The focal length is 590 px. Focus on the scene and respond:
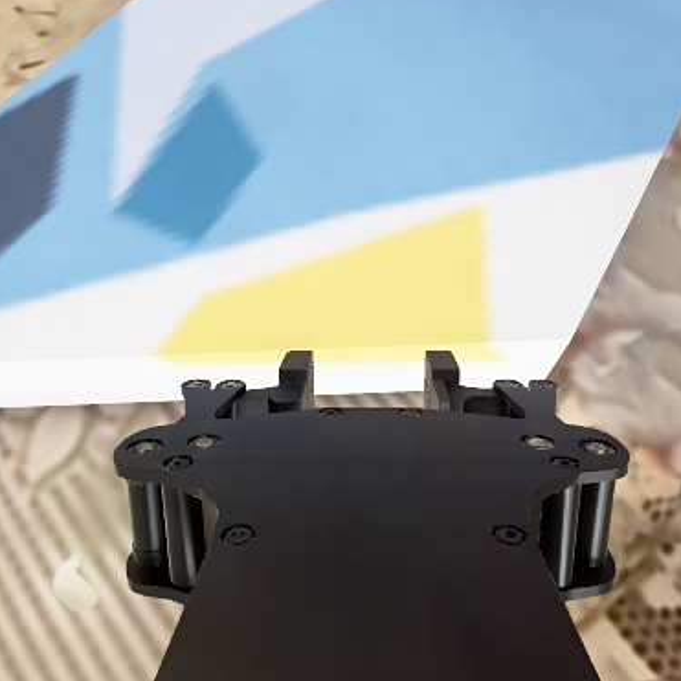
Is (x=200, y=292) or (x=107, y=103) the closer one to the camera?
(x=200, y=292)

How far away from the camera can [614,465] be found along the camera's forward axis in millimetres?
97

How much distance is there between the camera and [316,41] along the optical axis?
29.7 centimetres

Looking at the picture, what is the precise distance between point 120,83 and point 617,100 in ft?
0.773

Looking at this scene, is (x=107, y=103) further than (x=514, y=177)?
Yes

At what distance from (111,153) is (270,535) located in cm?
23.5

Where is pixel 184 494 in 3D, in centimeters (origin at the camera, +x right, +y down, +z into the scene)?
(-2.6, 2.5, 10.0)

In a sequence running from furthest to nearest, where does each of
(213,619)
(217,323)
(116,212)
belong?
(116,212)
(217,323)
(213,619)

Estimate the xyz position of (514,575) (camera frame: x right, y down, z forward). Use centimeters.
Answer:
(2.1, 2.8, 7.1)

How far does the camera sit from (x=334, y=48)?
0.294 meters

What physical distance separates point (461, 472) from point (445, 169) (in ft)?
0.619

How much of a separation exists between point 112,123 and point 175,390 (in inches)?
5.01

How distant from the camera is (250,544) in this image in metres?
0.078

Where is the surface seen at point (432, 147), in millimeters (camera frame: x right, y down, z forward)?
(41, -86, 262)

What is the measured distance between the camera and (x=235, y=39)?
299 mm

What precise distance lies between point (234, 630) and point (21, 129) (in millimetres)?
280

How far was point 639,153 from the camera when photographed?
0.842ft

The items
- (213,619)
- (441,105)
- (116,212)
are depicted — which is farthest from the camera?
(441,105)

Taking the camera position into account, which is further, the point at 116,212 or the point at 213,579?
the point at 116,212

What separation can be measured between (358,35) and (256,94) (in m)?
0.064

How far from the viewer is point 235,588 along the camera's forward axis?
0.230 ft

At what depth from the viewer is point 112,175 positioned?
0.261 metres

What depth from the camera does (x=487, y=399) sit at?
14.6 centimetres
